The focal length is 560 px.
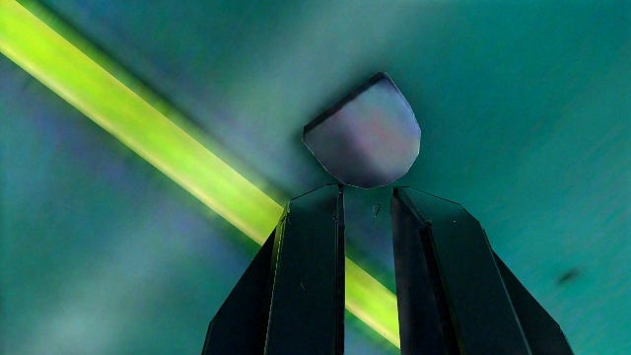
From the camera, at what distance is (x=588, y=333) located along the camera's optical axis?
0.122 meters

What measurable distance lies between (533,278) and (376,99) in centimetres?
5.3

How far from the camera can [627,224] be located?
11.1cm

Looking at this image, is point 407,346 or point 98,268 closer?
point 407,346

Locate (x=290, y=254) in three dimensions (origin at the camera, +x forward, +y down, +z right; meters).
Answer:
(0.068, 0.009, -0.003)

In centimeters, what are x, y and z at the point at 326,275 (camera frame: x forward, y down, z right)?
(6.5, 1.1, 0.1)

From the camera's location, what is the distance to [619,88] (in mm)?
100

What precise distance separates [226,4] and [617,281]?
0.096 meters

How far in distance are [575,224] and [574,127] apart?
2.0cm

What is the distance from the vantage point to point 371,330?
12.2 cm

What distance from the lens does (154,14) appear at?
9.6 cm

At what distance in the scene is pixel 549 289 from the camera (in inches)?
4.62

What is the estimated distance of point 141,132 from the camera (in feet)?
0.344

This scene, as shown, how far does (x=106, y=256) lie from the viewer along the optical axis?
0.381 feet

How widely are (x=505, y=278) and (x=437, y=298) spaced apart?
0.62 inches

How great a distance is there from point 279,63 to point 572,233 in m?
0.067

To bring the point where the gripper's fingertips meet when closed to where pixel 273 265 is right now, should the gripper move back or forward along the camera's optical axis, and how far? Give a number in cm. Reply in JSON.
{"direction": "back", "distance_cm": 3.1}

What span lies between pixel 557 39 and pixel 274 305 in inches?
2.75

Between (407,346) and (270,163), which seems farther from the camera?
(270,163)

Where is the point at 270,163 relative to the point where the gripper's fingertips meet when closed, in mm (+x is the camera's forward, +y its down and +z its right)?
(1, -6, -18)

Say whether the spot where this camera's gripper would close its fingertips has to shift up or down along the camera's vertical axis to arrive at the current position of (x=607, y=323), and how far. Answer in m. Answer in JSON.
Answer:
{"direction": "down", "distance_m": 0.028}

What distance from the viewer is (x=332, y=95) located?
10.1cm

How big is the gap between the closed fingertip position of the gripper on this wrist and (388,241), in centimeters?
1.3

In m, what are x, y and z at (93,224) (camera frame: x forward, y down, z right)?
(0.113, 0.009, -0.045)
